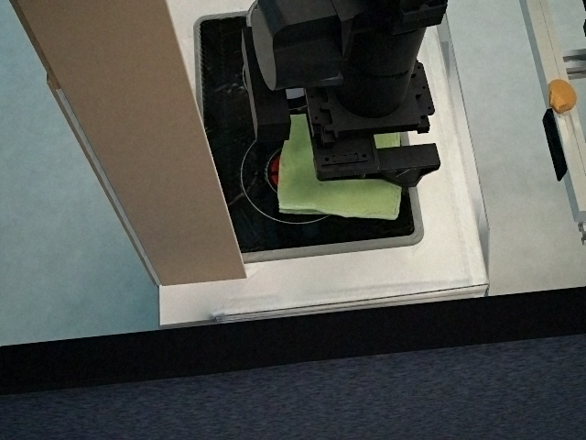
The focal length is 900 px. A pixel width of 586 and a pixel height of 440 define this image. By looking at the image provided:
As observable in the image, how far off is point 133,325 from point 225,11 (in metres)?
0.728

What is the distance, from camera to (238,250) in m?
0.733

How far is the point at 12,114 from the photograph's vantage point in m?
1.719

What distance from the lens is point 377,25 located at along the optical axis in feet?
2.009

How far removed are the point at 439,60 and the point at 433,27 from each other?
0.041 meters

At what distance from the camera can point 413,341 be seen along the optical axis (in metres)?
0.551

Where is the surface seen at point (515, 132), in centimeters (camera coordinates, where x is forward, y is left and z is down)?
(162.1, -40.2, -15.8)

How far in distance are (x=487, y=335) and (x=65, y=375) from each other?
0.856 ft

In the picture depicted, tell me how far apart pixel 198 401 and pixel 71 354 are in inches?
4.09

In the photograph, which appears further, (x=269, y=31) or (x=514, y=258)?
(x=514, y=258)

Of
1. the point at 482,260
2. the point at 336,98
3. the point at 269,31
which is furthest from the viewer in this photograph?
the point at 482,260

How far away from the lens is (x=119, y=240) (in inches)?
62.14

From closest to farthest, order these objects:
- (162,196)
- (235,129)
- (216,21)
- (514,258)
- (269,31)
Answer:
(269,31) → (162,196) → (235,129) → (216,21) → (514,258)

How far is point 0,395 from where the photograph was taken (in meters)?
0.570

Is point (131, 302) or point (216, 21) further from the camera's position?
point (131, 302)

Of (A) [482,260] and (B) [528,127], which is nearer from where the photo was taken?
(A) [482,260]

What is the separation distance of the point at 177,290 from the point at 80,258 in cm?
83.1

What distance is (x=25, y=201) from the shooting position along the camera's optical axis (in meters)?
1.629

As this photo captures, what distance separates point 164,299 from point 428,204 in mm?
247

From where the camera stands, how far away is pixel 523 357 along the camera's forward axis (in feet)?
1.948

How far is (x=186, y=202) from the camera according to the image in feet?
2.145

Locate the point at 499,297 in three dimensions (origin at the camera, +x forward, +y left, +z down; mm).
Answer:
(560, -129, 48)

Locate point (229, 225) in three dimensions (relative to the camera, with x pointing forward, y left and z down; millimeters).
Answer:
(692, 49, 5)
